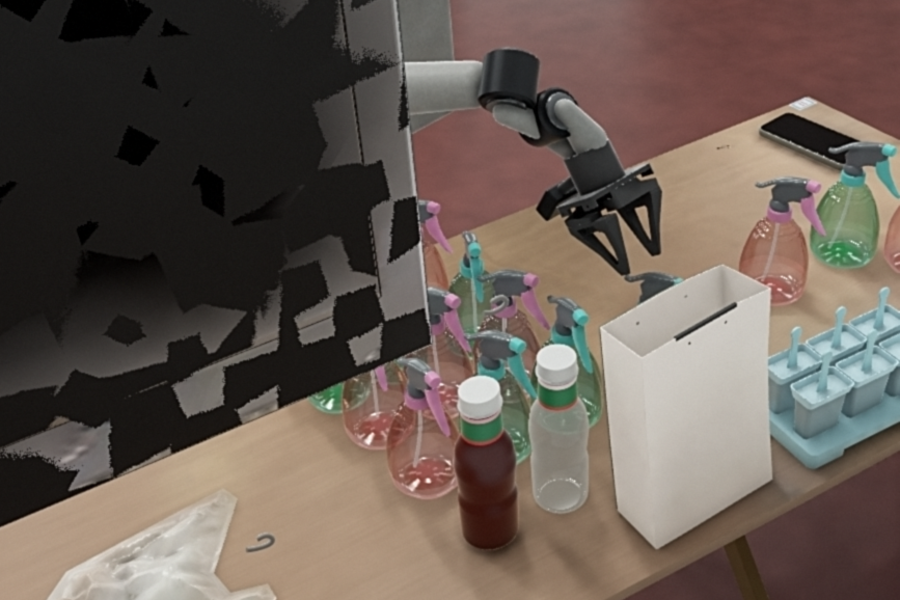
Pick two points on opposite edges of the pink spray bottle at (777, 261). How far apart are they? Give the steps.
Physical size ≈ 8.5 cm
Opposite edges: (740, 257), (808, 265)
Size in pixels = √((808 − 740)² + (265 − 257)²) = 68 px
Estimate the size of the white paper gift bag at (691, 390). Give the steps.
Physical size ≈ 26.5 cm
Opposite edges: (682, 280), (703, 522)
Size in pixels = √((703 − 682)² + (522 − 280)²) = 243 px
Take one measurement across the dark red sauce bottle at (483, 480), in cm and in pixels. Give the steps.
Physical size ≈ 6.1 cm
Opposite edges: (457, 484), (515, 476)
Size in pixels = √((515 − 457)² + (484 − 476)²) = 59 px
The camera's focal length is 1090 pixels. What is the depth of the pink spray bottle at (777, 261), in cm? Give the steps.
Distance from the camera = focal length × physical size / size in pixels = 1090 × 8.5 / 68 = 136.2 cm
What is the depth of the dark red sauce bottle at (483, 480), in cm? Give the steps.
Distance from the camera = focal length × physical size / size in pixels = 1090 × 6.1 / 59 = 112.7 cm
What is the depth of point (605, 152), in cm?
121.1
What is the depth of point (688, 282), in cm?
114.3
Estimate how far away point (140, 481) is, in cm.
131.7
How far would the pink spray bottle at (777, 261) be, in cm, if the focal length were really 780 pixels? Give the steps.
Distance from the camera = focal length × physical size / size in pixels = 780 × 8.5 / 68 = 97.5 cm
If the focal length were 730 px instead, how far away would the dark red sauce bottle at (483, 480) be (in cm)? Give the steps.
Distance from the camera = focal length × physical size / size in pixels = 730 × 6.1 / 59 = 75.5 cm
